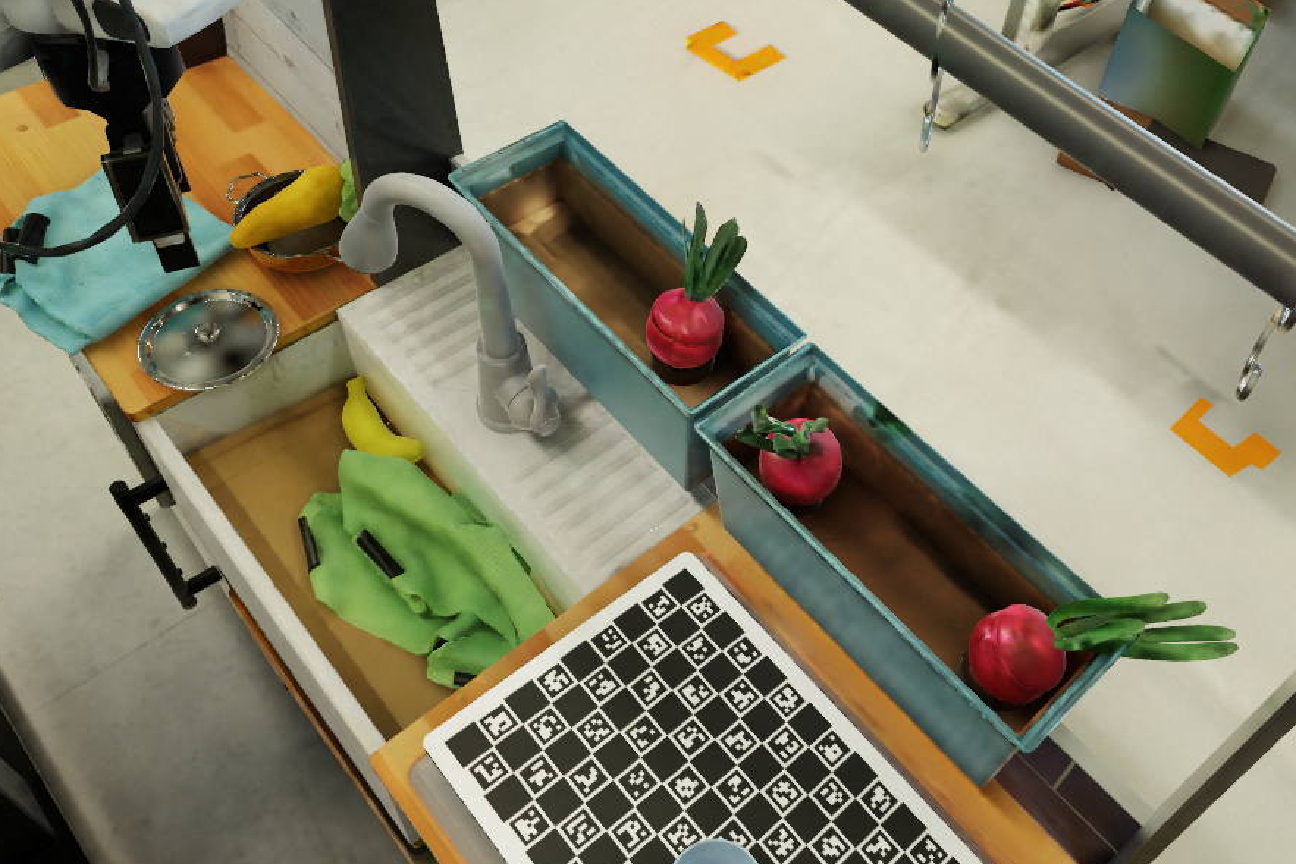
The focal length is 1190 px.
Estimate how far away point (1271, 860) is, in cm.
130.1
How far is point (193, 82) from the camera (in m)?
1.093
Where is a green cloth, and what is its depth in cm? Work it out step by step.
Position in the image: (443, 583)
Edges: (378, 636), (471, 503)
Span in the image = √((471 − 378)² + (636 − 503)²) = 162 px
Actual span ≈ 11.9 cm
Distance = focal length × actual span ÷ span in the image = 1190 × 11.9 ÷ 162 = 87.4 cm
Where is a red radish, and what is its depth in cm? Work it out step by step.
Position in the image: (1014, 675)
Edges: (970, 665), (1204, 611)
Span in the image = √((1204 − 970)² + (665 − 611)²) = 240 px
Actual span ≈ 13.0 cm
Distance = focal length × actual span ÷ span in the image = 1190 × 13.0 ÷ 240 = 64.5 cm
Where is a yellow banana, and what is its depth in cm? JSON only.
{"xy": [360, 412], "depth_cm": 96.0}
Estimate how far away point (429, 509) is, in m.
0.872
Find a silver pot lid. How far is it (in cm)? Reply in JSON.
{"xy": [223, 338], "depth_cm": 90.8}
